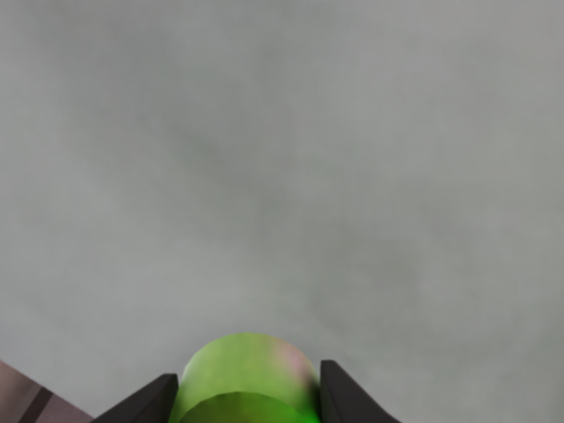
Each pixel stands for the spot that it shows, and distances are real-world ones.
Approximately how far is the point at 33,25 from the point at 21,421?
394mm

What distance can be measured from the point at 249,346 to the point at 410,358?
65 millimetres

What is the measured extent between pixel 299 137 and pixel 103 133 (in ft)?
0.156

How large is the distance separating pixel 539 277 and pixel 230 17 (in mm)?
104

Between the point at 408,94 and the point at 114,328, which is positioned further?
the point at 114,328

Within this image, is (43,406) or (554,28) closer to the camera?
(554,28)

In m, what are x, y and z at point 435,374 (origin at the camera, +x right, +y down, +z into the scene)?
(0.044, 0.047, 0.155)

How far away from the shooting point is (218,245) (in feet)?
0.466

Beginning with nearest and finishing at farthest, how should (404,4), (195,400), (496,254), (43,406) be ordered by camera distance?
(195,400)
(404,4)
(496,254)
(43,406)

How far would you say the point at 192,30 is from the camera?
4.88 inches

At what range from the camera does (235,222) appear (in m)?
0.140

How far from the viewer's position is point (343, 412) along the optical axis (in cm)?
7.7

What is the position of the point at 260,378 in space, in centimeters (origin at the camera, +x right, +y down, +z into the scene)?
(-0.4, 3.0, 9.7)

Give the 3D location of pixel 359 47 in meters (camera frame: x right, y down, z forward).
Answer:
(0.018, -0.038, 0.125)

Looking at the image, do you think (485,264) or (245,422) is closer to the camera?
(245,422)

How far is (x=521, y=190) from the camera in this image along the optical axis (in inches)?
5.36

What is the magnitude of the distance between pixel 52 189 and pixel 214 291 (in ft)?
0.160

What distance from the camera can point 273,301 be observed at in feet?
0.484

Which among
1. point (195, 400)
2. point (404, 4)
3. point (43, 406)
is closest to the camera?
point (195, 400)

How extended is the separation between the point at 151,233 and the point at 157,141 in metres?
0.024

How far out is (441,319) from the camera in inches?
5.87

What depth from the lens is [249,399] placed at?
0.315ft

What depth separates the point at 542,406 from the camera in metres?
0.159
